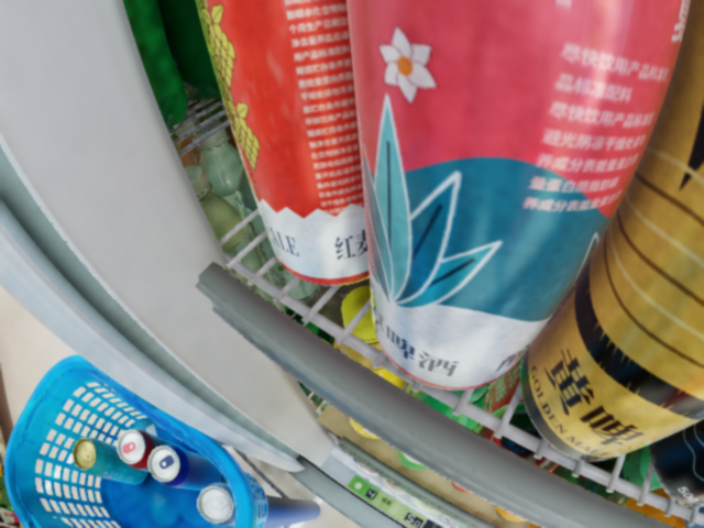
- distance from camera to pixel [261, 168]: 10.7 centimetres.
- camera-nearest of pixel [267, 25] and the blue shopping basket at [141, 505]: Pixel [267, 25].
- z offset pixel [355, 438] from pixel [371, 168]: 29.9 centimetres.
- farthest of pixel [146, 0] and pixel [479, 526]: Pixel [479, 526].
